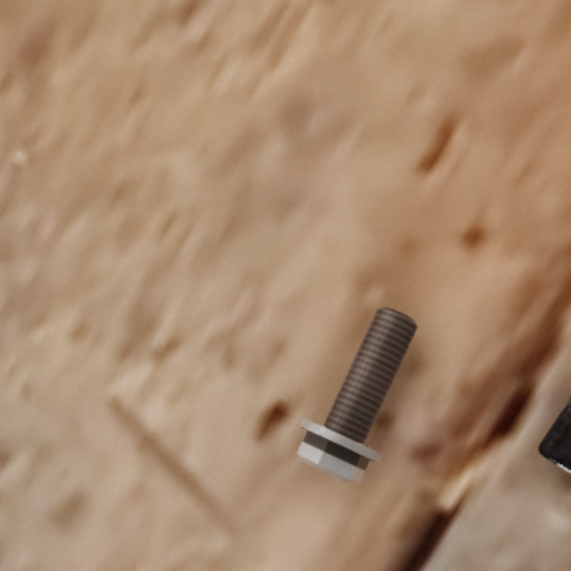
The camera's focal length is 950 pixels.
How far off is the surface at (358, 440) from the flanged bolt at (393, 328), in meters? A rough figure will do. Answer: 0.02 meters
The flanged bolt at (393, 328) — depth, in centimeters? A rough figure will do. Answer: 14 centimeters
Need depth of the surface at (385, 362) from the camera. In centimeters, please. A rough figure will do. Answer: 14 centimeters
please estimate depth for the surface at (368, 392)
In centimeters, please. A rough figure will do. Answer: 14 centimeters
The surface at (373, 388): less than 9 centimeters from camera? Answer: no
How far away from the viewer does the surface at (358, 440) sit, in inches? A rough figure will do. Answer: 6 inches
